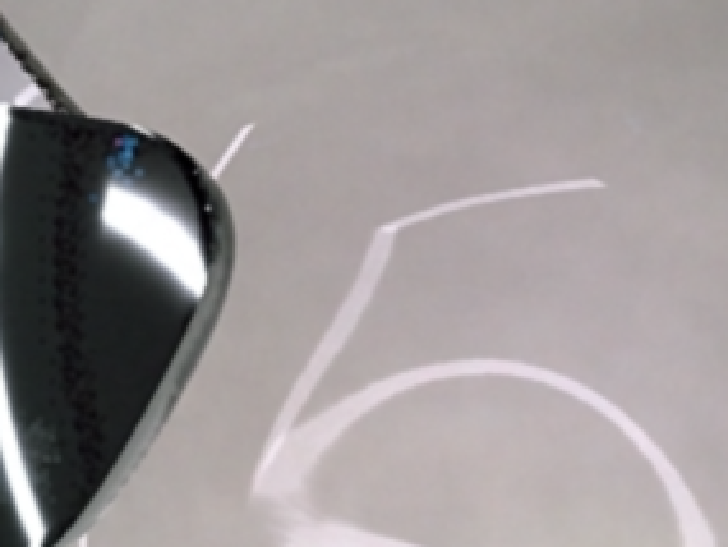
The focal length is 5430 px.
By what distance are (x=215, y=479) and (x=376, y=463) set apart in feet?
0.049

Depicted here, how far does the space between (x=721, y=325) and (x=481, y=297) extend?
0.073 ft

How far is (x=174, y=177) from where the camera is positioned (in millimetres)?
393

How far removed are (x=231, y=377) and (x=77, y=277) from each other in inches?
4.26

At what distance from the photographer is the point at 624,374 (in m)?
0.498

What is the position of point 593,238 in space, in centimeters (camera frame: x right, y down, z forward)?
(2.1, -0.3, 50.1)

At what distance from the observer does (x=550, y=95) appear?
500 millimetres

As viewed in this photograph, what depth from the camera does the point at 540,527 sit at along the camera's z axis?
0.495 metres

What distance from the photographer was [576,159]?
501 millimetres

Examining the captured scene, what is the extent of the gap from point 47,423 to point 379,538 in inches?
4.28

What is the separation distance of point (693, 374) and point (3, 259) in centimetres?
11.8

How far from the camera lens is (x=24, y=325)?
39.2cm

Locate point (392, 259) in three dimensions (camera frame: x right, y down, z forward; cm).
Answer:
(0.3, -0.1, 50.2)

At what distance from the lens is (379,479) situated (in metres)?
0.497

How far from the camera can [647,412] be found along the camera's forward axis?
0.497m

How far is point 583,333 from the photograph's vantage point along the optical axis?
50.0cm

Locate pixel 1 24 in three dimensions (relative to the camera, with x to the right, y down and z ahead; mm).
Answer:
(-27, -18, 402)

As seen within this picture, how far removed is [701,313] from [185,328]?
11.7 centimetres
